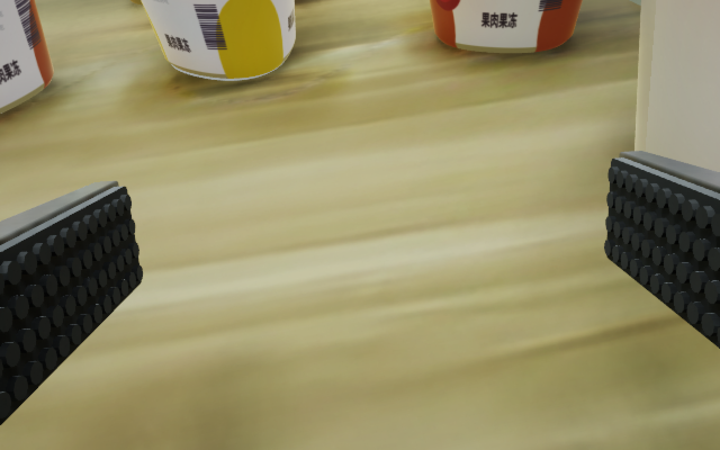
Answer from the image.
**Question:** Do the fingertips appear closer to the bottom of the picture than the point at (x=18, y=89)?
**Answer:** yes

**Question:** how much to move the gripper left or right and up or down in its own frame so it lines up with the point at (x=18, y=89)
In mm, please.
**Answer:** left 157mm, up 18mm

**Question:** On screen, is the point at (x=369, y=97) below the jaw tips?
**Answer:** no

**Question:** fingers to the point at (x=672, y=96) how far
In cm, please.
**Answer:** around 8.7cm

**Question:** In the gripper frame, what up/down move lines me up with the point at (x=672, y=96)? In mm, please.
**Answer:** up 22mm

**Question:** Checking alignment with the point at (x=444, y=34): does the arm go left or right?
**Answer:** right

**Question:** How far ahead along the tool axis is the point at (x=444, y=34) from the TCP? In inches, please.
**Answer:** around 6.5in

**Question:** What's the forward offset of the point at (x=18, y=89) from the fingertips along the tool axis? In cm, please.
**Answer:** around 14.7cm

